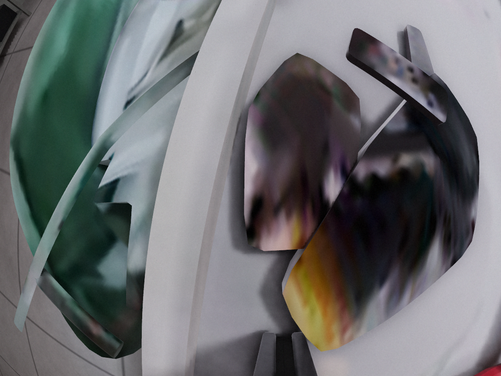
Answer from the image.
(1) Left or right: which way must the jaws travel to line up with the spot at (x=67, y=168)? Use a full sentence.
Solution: Compared with the jaws, the spot at (x=67, y=168) is off to the left.
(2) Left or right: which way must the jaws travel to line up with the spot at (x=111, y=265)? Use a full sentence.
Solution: Compared with the jaws, the spot at (x=111, y=265) is off to the left.
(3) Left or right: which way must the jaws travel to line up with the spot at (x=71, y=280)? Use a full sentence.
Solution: Compared with the jaws, the spot at (x=71, y=280) is off to the left.
